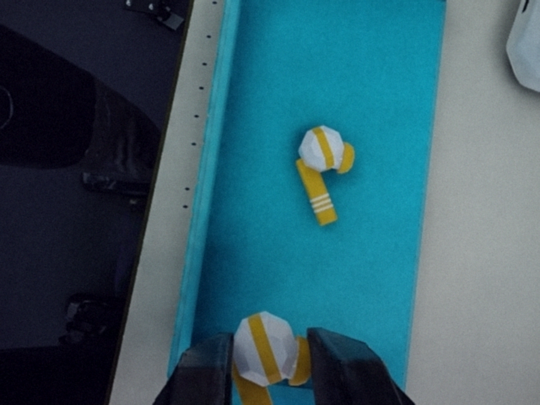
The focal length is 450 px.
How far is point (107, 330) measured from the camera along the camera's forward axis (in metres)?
0.53

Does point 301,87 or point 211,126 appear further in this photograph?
point 301,87

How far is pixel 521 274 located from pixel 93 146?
32.1 centimetres

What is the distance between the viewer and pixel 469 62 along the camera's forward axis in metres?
0.16

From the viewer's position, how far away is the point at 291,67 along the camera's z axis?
158 millimetres

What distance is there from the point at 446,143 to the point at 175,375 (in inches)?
5.16

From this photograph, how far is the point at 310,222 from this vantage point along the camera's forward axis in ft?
0.51

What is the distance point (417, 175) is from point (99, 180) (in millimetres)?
466

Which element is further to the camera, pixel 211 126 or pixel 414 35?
pixel 414 35

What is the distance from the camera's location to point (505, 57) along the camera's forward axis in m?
0.17

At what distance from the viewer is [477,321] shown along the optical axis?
0.16 meters

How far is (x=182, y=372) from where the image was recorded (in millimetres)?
67

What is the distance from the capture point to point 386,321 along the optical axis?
0.500 ft

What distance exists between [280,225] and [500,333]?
8.6cm

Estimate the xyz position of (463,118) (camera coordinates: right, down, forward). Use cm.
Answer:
(7.1, -3.1, 16.2)

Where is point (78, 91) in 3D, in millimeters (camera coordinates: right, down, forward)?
(-148, -86, 343)

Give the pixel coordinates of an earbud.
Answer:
(277, 356)

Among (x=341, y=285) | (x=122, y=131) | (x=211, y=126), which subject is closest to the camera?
(x=211, y=126)
